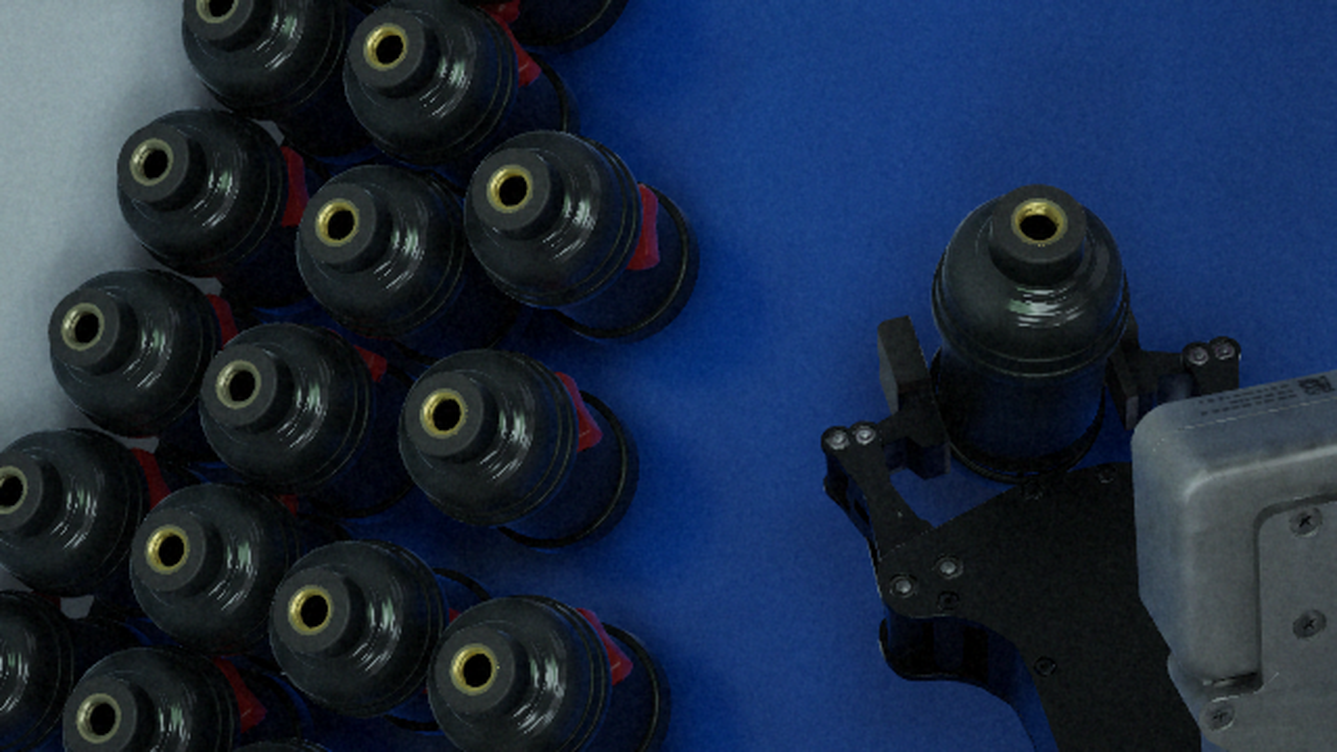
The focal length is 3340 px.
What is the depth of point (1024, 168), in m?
0.79
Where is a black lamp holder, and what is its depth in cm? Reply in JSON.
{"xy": [333, 414], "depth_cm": 77.4}
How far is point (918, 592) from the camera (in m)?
0.69
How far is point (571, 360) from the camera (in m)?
0.82
